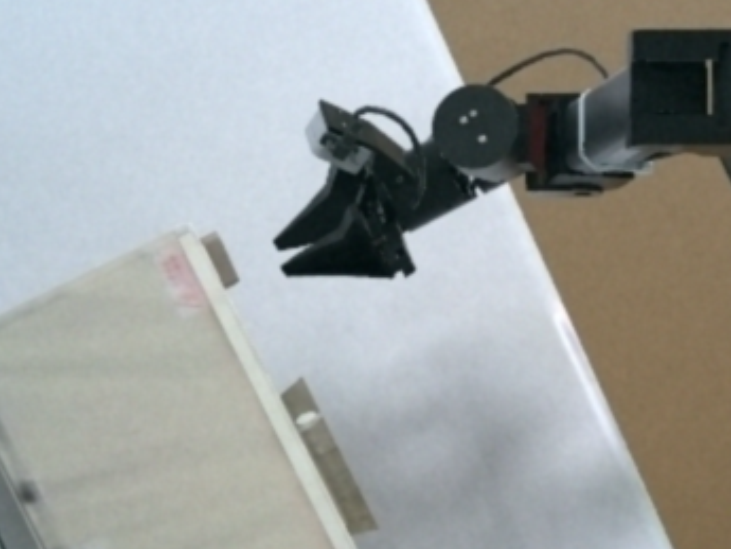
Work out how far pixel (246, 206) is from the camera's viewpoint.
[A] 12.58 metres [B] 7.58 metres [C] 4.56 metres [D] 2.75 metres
[C]
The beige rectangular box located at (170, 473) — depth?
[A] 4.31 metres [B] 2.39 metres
[A]
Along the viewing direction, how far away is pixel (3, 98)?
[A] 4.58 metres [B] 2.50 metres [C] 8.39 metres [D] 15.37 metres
[A]
